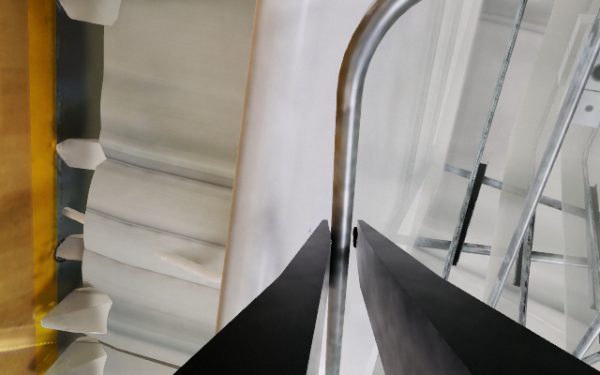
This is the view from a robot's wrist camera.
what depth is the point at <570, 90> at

0.164 m

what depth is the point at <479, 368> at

0.061 m

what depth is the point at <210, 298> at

0.772 m

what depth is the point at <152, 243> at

0.767 m

